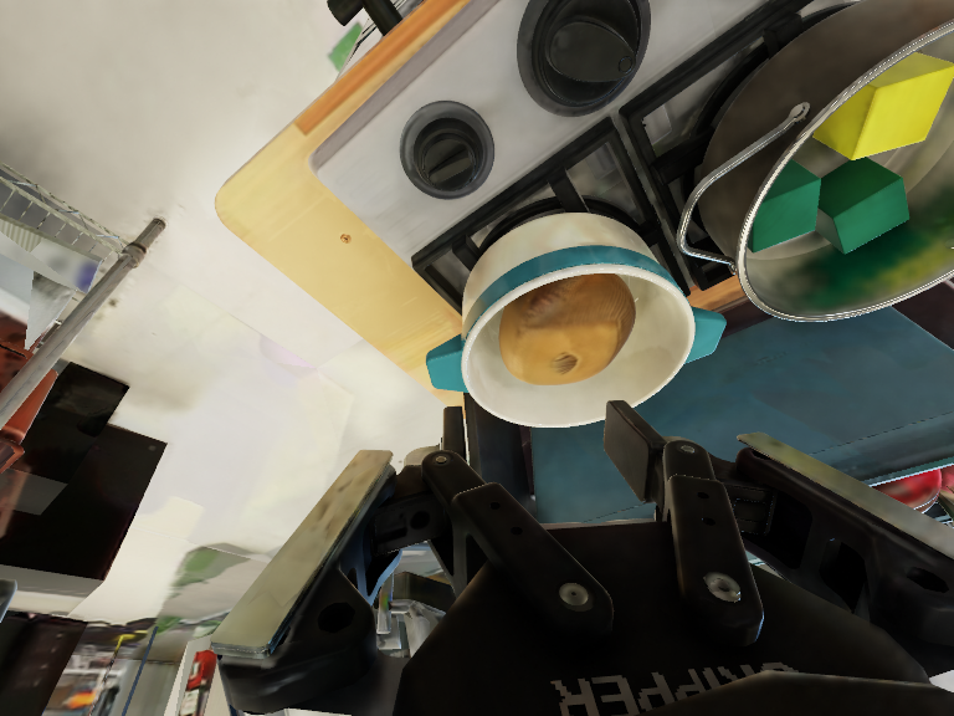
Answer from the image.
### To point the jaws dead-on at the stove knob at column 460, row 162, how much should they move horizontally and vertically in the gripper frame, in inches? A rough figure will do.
Move the gripper 1 inch left and 4 inches up.

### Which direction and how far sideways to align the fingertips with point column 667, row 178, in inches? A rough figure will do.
Something like 3 inches right.

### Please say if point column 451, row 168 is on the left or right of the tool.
I'd say left.

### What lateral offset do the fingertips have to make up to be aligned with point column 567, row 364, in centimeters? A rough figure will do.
Approximately 3 centimeters right.

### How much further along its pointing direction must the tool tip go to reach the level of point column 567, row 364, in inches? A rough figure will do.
Point column 567, row 364 is 3 inches ahead.

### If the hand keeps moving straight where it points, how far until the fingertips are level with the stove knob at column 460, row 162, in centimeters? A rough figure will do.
I'd say 7 centimeters.

